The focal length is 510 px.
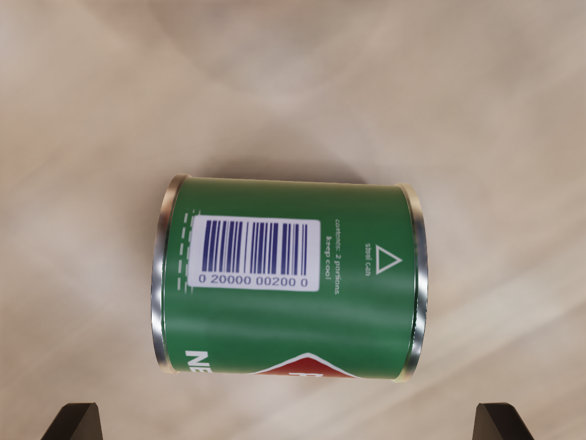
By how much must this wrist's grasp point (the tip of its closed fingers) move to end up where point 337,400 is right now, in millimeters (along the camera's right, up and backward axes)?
(21, -38, -108)

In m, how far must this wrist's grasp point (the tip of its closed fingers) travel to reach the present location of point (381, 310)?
0.04

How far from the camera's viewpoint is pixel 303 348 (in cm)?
14.6

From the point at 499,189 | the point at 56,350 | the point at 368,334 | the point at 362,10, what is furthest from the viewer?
the point at 56,350

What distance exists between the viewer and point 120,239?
205 mm

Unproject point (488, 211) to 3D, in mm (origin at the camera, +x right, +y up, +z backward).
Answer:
(76, 3, -200)

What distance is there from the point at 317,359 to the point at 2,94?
0.14 metres

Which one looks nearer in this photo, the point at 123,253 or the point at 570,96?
the point at 570,96

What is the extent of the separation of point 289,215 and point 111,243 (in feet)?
0.30

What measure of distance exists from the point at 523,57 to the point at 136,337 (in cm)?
18.7

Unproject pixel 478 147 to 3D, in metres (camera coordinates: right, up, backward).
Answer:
(0.069, 0.027, -0.191)

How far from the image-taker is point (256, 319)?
0.14 metres

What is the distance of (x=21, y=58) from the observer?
0.594 feet

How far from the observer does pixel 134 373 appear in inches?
8.93

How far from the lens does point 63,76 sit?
0.601ft

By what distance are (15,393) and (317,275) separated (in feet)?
0.56

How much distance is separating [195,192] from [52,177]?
75 mm

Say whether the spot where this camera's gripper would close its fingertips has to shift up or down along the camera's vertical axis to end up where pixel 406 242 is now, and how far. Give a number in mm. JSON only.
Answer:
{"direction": "up", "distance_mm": 37}

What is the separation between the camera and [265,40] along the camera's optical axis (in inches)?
7.04

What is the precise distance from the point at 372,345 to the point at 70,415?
80 millimetres

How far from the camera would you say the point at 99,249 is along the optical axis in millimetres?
206

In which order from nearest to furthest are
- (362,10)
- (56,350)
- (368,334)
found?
1. (368,334)
2. (362,10)
3. (56,350)

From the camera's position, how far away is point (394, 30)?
177 millimetres

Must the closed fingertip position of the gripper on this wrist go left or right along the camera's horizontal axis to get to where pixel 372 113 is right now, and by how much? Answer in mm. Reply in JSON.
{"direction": "right", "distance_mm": 30}

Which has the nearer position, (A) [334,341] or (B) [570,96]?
(A) [334,341]

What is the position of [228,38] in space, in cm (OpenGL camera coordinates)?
(-2.3, 6.3, -17.9)

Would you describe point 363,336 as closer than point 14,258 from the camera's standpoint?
Yes
